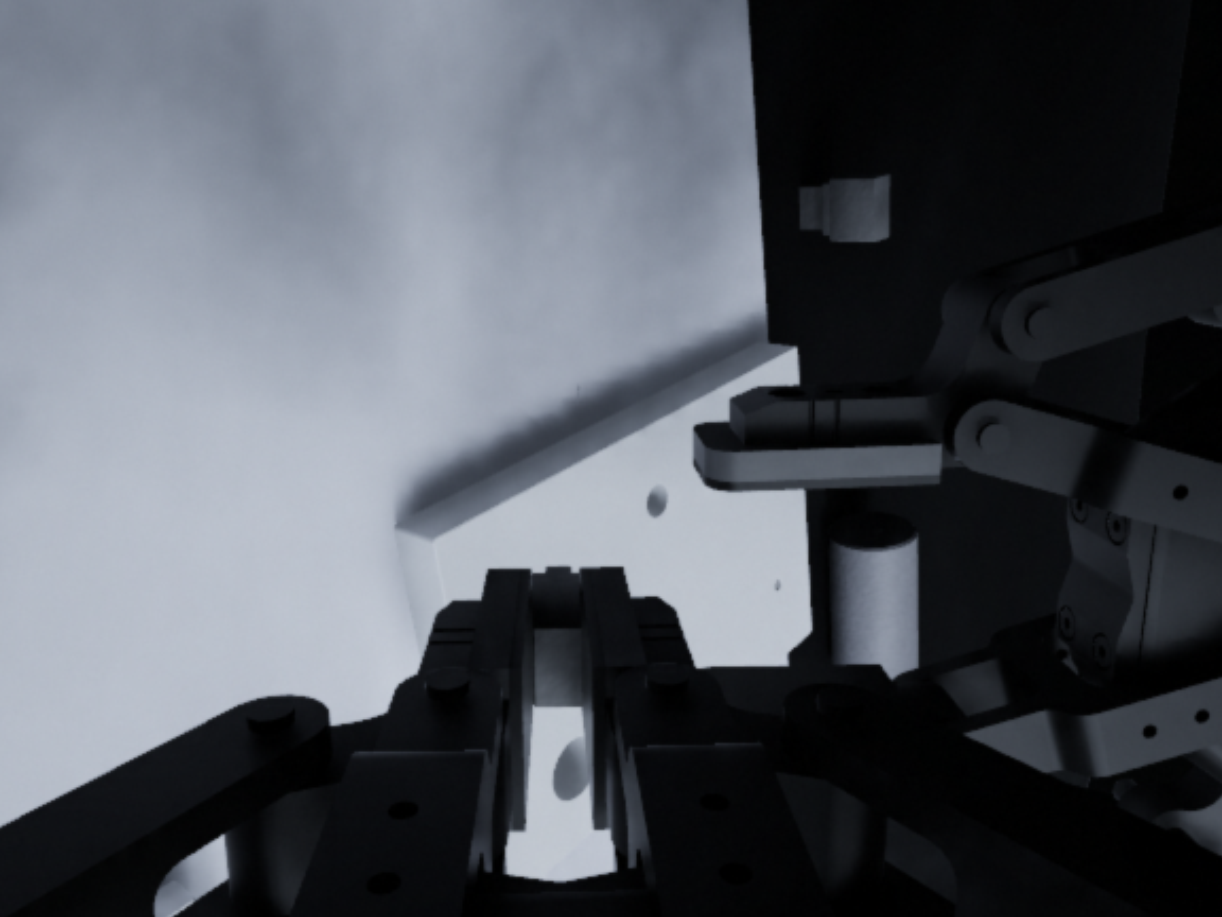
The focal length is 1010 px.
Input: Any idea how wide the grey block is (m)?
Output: 0.021
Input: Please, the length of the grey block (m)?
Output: 0.030
